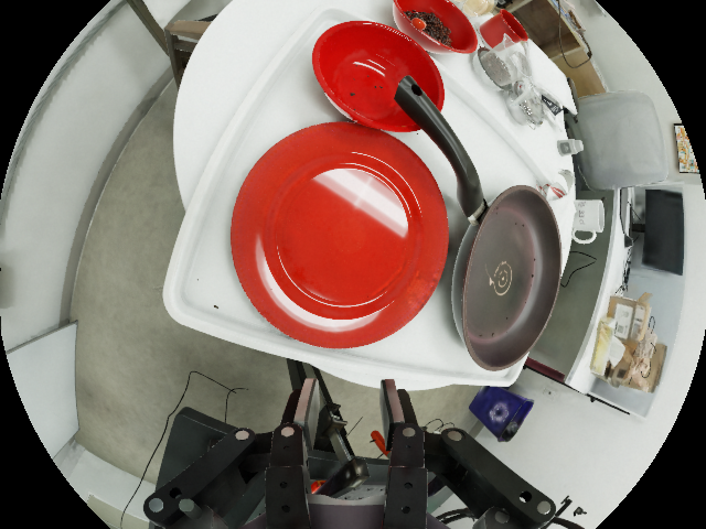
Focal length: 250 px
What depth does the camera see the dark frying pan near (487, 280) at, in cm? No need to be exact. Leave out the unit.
37

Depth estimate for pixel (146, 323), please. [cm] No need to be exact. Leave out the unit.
78

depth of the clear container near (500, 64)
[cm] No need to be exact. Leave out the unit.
27

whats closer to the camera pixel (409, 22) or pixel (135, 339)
pixel (409, 22)

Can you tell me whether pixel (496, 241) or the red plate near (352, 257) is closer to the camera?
red plate near (352, 257)

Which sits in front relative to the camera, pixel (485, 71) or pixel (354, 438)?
pixel (485, 71)

